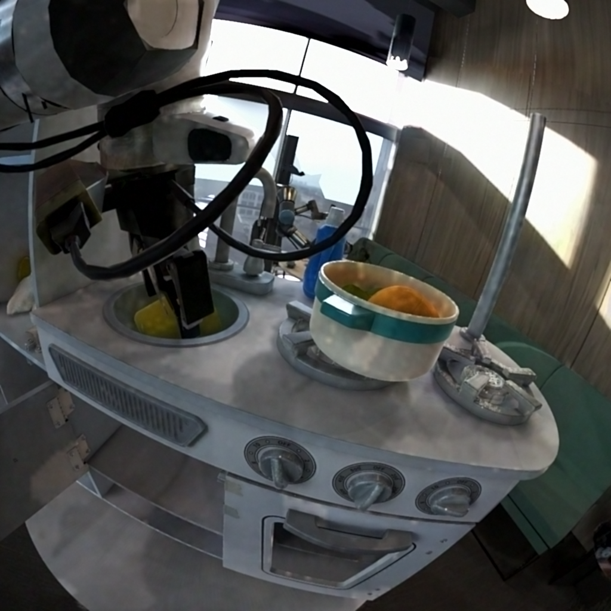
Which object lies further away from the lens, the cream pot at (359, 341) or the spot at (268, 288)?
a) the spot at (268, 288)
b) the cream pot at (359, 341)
a)
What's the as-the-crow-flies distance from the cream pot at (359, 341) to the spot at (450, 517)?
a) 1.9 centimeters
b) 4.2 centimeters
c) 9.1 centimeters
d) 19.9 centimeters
d)
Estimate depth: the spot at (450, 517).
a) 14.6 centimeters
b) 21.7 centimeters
b)
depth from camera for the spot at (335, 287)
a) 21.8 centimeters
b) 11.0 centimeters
a)
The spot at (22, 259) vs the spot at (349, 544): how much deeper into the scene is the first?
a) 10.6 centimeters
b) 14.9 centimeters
b)
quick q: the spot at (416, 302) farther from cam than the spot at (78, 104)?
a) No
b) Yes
b)
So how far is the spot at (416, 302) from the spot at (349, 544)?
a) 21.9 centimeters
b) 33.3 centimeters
a)
